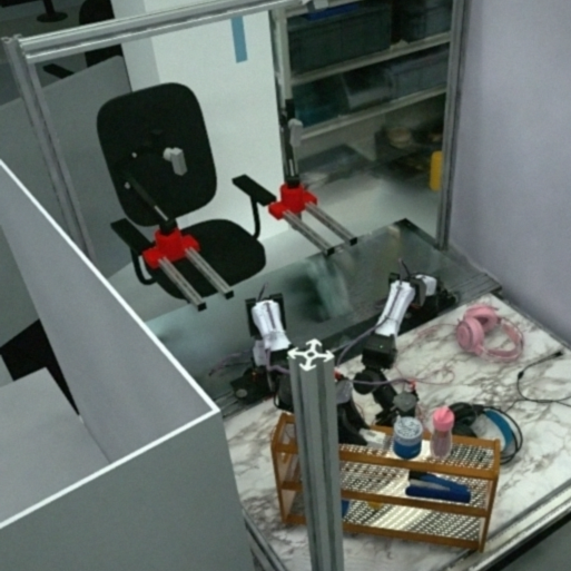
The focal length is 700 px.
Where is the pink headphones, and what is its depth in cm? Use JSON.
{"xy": [472, 340], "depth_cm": 212.0}
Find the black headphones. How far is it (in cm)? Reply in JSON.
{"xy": [504, 427], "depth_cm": 191.3}
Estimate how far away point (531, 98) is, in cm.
199.6
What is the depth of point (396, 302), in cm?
186.9
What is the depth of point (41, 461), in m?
1.91
